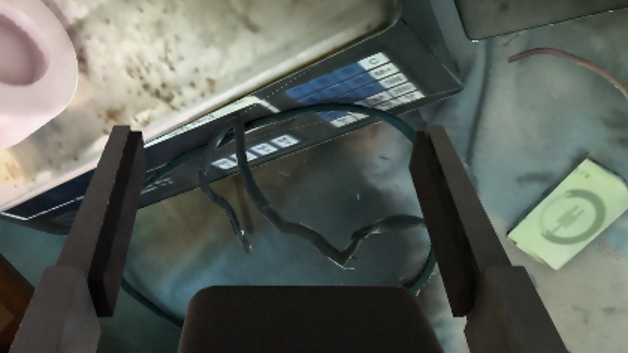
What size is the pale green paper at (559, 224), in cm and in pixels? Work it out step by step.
Physical size: about 7.1 cm
Edges: (527, 254), (617, 172)
Size in the image = sqrt((617 - 527)^2 + (254 - 172)^2) = 122 px
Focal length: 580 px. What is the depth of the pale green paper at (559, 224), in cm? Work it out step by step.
Depth = focal length * physical size / size in the image = 580 * 7.1 / 122 = 33.8 cm
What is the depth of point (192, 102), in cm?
27.0
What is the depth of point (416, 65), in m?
0.285
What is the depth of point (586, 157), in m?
0.315
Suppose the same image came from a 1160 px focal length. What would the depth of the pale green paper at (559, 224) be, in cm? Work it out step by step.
Depth = focal length * physical size / size in the image = 1160 * 7.1 / 122 = 67.5 cm
